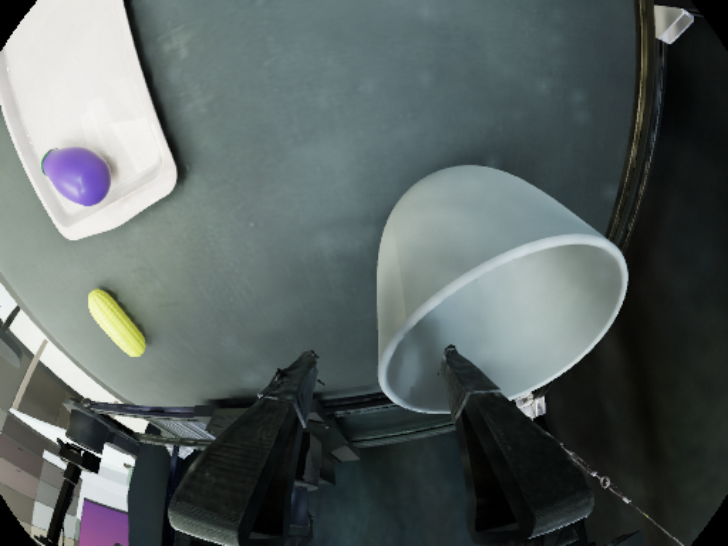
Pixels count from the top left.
By my estimate, the surface at (x=434, y=330) is 18.9cm from the camera.
In this image, the depth of the grey container at (x=491, y=258) is roughly 7.9cm.
Comparing how far the yellow corn at (x=124, y=337) and the purple eggplant at (x=74, y=171) are from the camera, the nearer is the purple eggplant.
Seen from the camera, the surface at (x=208, y=332) lies at a depth of 25.5cm.
